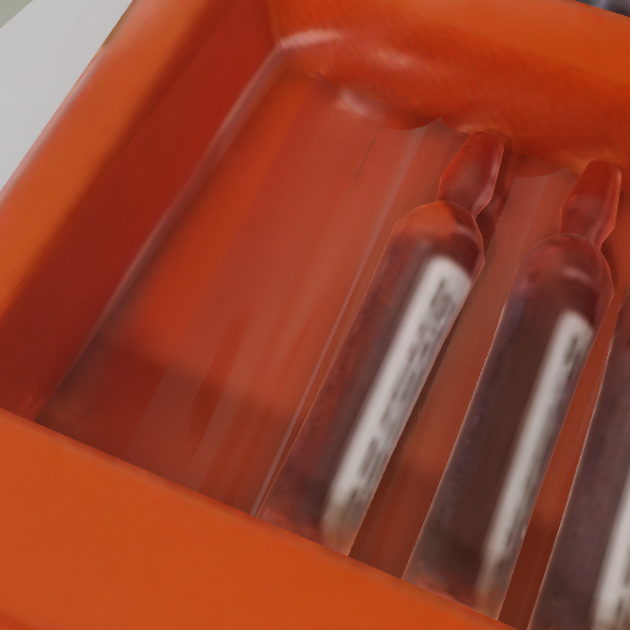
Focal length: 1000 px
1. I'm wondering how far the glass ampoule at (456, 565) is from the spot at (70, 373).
7.6 centimeters
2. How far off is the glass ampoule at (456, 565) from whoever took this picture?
14.6 centimeters
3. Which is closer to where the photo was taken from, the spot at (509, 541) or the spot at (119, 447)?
the spot at (509, 541)
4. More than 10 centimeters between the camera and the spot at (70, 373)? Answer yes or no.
yes
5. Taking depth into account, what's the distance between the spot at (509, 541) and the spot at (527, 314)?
3.6 centimeters
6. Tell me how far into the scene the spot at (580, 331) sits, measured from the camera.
16.0 centimeters
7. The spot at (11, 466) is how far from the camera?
14.4 centimeters
